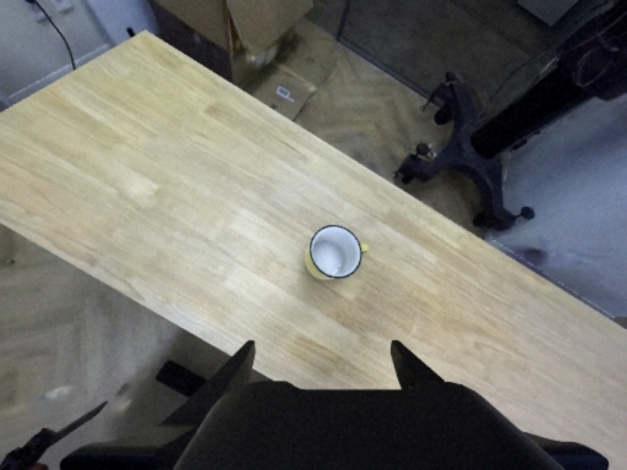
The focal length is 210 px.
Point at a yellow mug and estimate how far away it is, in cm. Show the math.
Pixel: (326, 253)
Edge pixels: (320, 278), (348, 230)
Apparent size = sqrt((348 - 320)^2 + (278 - 230)^2) = 56 px
Physical size ≈ 10.6 cm
Distance = focal length * physical size / apparent size = 210 * 10.6 / 56 = 39.8 cm
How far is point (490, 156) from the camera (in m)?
1.289
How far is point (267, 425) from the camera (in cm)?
2.5
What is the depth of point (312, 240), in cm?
36.3
